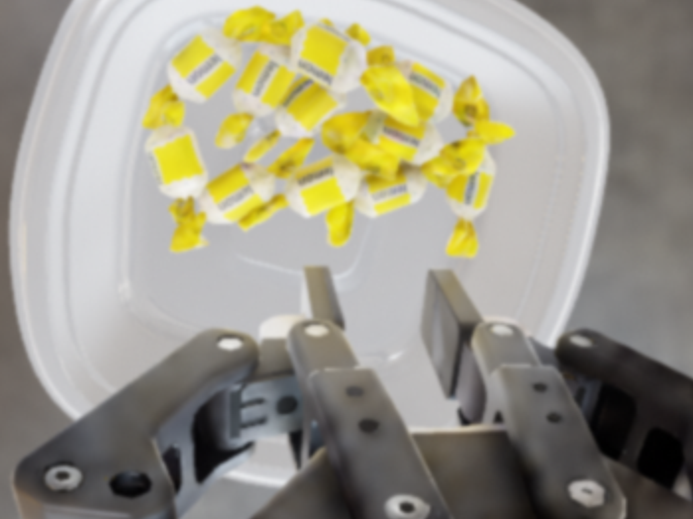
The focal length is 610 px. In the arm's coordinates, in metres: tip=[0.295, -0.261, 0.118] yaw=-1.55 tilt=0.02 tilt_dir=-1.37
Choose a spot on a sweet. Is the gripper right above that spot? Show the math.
Sweet: at (412, 185)
Where the gripper would land: (347, 234)
Offset right in the image ≈ 0.019 m
Offset up in the image ≈ 0.023 m
Image right, in the arm's axes = (cos(yaw), sin(yaw)) = (cos(-1.55), sin(-1.55)) = (0.021, -1.000)
Image up, in the arm's axes = (-sin(yaw), cos(yaw)) = (1.000, 0.021)
Move = offset right × image right + offset up × image up = 0.019 × (0.021, -1.000) + 0.023 × (1.000, 0.021) = (0.023, -0.019) m
New position = tip + move = (0.295, -0.261) + (0.023, -0.019) = (0.318, -0.280) m
Length of the move = √(0.023² + (-0.019)²) = 0.030 m
Lined up (within 0.02 m)? 0.030 ≥ 0.02, so no
